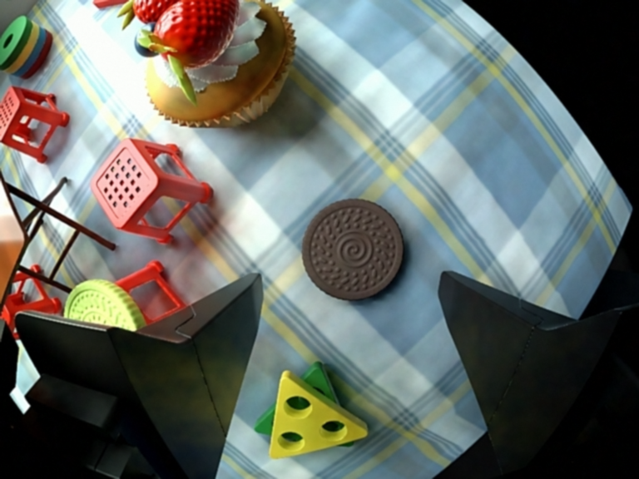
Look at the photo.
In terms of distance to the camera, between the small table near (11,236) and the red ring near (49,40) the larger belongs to the red ring.
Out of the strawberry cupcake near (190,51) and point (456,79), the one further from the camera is point (456,79).
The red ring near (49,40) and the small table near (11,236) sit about 19 cm from each other.
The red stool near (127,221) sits 10 cm from the camera.
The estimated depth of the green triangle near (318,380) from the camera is 14 cm.
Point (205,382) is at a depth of 6 cm.
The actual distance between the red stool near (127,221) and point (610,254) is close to 27 cm.
